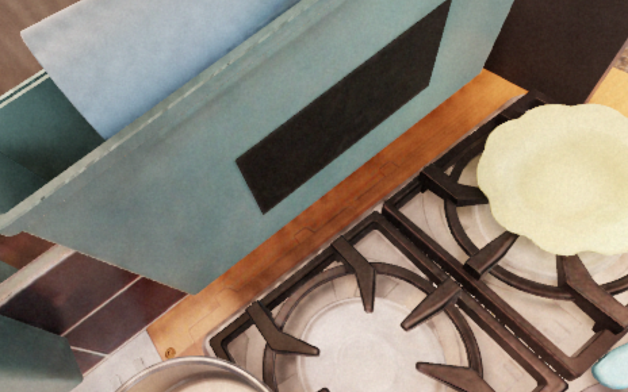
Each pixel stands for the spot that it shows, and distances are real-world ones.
Pixel [190, 93] to pixel [337, 314], how far? Measured point to point, pixel [190, 93] and pixel [337, 314] are 15.1 cm apart.
Would the light blue cylinder at pixel [125, 43] be more than 20 cm from the camera in this shot? Return a boolean. false
please estimate depth for pixel [190, 93] Pixel [190, 93] has a depth from the camera of 10.1 cm.
Tell me the distance from the viewpoint to pixel [175, 346]. Seen from the camera, pixel [175, 346] lies at a depth of 22.4 cm.
in the picture how much farther away pixel [623, 75] is than pixel [337, 314] Behind pixel [337, 314], at a greater camera distance, sits pixel [623, 75], by 8.7 cm.
From the viewpoint of this shot, is pixel [76, 353] under 10 cm away? Return a boolean. false
Say whether pixel [336, 369] is located less than 50 cm from the camera that shot this. Return a boolean. true
Depth of pixel [370, 11] from the viewer? Looking through the camera, pixel [370, 11] is about 13.4 cm away.
